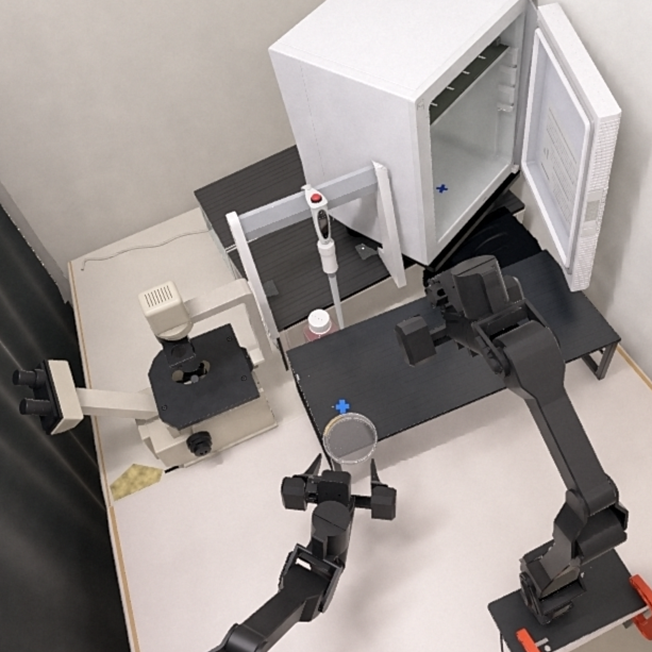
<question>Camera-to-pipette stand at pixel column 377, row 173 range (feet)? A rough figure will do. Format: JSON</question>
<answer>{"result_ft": 4}</answer>
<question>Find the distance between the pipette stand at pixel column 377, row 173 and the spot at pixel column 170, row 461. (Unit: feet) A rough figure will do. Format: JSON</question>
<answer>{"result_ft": 2}</answer>
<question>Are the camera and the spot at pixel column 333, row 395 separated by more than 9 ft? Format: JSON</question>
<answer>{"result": false}</answer>
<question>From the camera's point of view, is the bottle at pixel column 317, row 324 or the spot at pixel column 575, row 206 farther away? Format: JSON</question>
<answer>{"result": "bottle at pixel column 317, row 324"}</answer>
